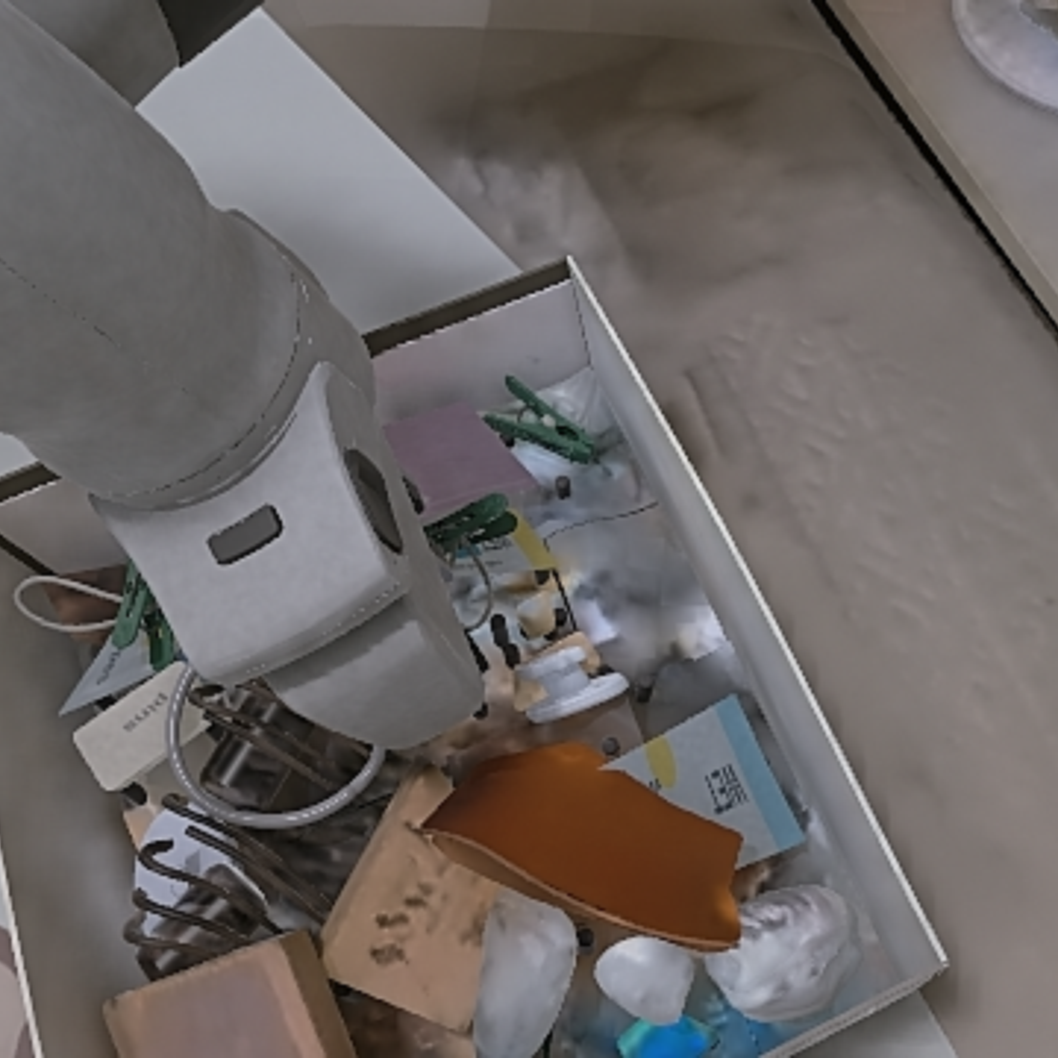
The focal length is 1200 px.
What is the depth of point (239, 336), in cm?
31.2
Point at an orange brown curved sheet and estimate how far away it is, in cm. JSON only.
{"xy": [615, 865], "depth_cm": 43.0}
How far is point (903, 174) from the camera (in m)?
0.70
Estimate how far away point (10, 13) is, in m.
0.25
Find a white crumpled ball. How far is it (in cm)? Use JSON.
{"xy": [797, 924], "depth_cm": 43.1}
